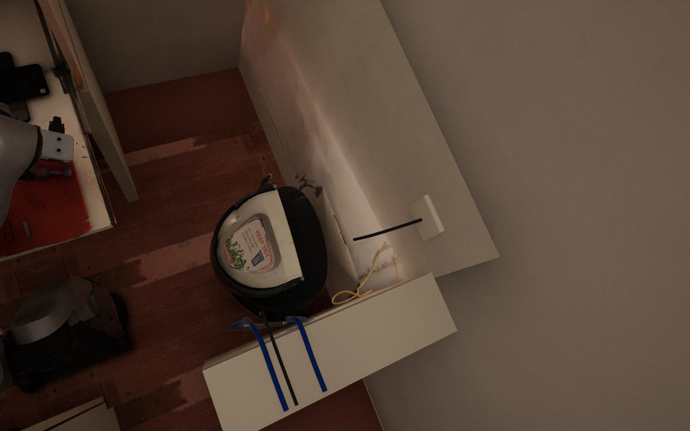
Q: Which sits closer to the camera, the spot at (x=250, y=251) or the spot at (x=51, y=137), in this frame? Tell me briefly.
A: The spot at (x=51, y=137), I think.
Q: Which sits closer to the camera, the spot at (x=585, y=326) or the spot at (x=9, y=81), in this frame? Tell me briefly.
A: The spot at (x=585, y=326), I think.
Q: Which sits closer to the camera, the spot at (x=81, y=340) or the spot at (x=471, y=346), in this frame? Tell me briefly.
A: The spot at (x=471, y=346), I think.
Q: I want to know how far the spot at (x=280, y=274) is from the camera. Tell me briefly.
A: Roughly 46.9 inches from the viewpoint.
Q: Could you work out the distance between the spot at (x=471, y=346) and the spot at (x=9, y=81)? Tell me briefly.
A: Close to 42.0 inches.
